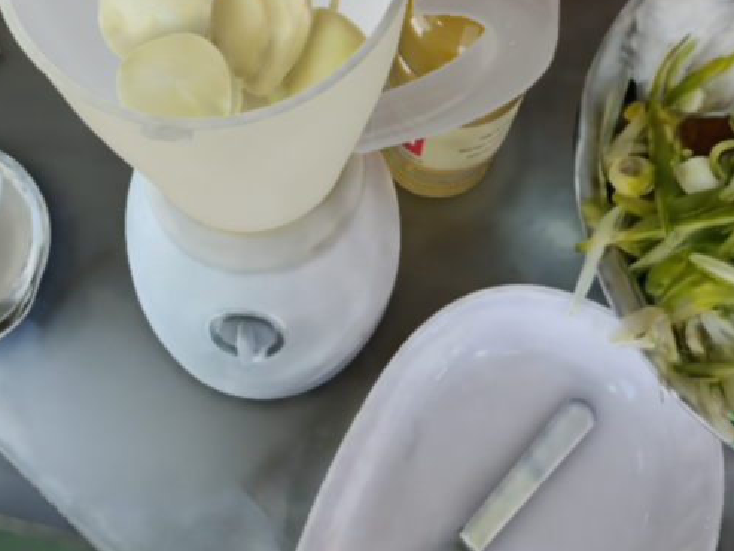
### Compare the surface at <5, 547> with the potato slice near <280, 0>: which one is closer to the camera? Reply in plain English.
Should be the potato slice near <280, 0>.

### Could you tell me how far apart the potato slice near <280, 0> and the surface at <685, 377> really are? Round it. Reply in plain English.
About 33 cm apart.

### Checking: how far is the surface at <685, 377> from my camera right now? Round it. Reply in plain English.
About 62 cm.

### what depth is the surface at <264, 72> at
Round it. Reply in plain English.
It's about 44 cm away.

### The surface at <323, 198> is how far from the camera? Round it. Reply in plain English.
Looks like 52 cm.

